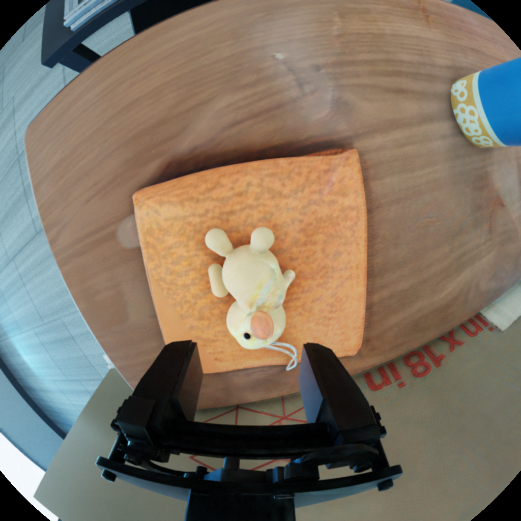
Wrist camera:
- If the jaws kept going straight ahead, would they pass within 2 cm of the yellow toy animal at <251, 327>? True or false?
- True
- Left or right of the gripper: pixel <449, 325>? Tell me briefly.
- Right for pixel <449, 325>.
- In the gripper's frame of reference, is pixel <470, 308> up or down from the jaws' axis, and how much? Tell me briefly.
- Go 2.2 cm down.
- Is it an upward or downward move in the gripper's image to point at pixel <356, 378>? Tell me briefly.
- The gripper should go down.
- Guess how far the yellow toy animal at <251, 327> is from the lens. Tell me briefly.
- Around 11.6 cm.
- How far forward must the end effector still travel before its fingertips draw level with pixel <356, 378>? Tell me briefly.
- Close to 5.4 cm.
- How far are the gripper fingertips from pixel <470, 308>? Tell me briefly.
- Around 22.7 cm, I'd say.
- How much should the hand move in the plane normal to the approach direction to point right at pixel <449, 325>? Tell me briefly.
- You'd move 19.1 cm right and 3.8 cm down.
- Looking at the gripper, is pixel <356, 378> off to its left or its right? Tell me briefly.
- Should be right.
